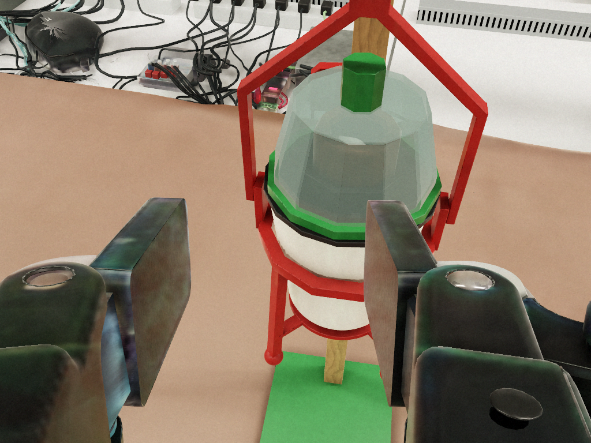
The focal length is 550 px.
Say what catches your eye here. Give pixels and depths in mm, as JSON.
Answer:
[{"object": "dark grey disc", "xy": [315, 236], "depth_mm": 224}, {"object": "dome", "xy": [347, 152], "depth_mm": 202}, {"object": "red hanger", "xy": [285, 59], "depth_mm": 207}]

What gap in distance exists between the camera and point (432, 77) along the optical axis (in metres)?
1.069

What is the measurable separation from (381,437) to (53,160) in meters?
0.653

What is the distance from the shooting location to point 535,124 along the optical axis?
3.155 feet

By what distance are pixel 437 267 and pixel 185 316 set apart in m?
0.629

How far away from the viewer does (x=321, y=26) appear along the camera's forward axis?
0.652 ft

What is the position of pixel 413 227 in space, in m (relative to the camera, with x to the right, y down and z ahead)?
(0.020, 0.001, 0.091)

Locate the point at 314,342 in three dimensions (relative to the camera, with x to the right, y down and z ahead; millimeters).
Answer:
(22, 142, 644)

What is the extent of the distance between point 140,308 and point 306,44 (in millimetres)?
148

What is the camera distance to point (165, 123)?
0.940 meters

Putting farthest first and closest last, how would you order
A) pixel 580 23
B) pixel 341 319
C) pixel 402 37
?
pixel 580 23, pixel 341 319, pixel 402 37

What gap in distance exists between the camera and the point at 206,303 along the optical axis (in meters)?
0.682

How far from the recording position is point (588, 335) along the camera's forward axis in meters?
0.061

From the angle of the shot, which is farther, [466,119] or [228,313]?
[466,119]

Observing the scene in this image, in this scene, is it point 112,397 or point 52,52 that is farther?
point 52,52

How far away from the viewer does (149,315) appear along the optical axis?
8.2 centimetres

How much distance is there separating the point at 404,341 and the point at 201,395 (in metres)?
0.563

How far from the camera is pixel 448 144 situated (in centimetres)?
88.9
